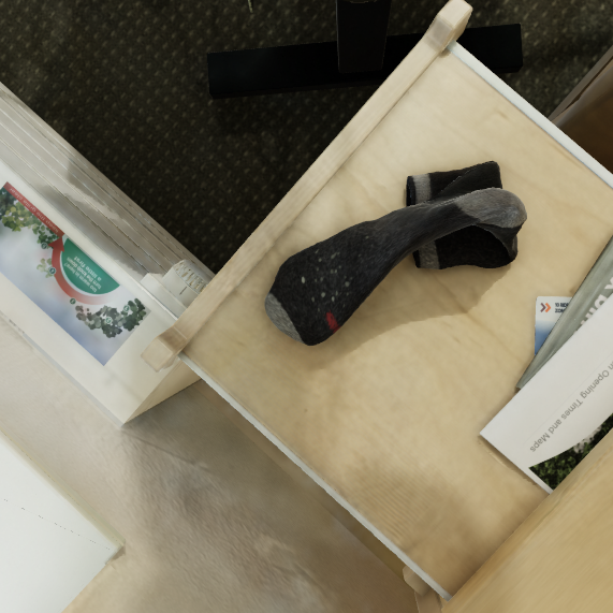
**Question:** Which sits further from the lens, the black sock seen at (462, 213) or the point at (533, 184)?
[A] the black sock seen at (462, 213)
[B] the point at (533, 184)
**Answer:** B

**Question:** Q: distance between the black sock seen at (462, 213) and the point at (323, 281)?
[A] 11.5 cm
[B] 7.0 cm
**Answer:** A

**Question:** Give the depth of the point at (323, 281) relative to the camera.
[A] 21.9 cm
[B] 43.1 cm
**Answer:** B

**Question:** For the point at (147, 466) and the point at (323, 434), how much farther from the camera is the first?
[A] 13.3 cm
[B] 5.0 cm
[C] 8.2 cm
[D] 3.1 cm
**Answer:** C

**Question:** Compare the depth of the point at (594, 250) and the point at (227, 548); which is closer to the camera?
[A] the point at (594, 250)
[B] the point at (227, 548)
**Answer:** A

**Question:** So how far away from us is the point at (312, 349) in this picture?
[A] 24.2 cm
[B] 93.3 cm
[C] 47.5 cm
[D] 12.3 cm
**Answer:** C

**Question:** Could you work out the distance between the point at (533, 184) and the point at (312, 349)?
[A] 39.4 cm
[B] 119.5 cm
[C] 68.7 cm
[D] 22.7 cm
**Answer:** D

